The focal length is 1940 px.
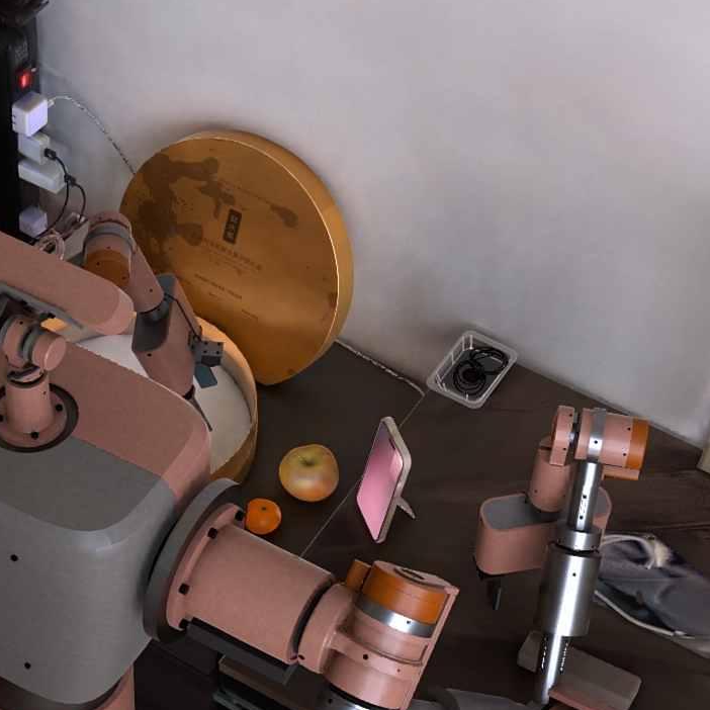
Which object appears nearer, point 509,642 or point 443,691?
point 443,691

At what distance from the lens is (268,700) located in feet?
8.504

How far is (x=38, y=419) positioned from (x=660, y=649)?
2.798ft

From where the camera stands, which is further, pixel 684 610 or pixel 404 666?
pixel 684 610

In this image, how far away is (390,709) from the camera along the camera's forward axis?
1791 millimetres

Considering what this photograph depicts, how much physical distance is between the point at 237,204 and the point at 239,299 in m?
0.135

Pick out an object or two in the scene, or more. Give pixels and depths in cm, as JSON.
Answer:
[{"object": "zip bag", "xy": [663, 573], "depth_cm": 234.8}, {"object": "orange mandarin", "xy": [263, 517], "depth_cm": 248.4}, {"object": "clear plastic tray", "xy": [444, 373], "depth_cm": 254.3}, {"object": "smartphone", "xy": [378, 490], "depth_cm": 231.9}, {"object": "apple", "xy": [307, 469], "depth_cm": 249.9}]

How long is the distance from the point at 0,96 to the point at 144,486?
1.019m

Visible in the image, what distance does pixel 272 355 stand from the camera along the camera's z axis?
2638 mm

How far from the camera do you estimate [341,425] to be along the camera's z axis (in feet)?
8.654

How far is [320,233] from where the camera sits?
8.321ft

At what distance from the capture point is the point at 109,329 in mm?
1734

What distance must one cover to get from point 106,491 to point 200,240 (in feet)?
2.953

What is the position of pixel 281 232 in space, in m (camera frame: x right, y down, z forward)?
(-0.097, -0.162, 2.562)

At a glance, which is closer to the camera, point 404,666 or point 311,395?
point 404,666

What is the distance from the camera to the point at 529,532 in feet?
6.977

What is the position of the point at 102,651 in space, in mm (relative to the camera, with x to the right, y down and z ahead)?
(-244, 287, 1876)

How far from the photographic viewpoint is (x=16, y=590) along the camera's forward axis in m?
1.831
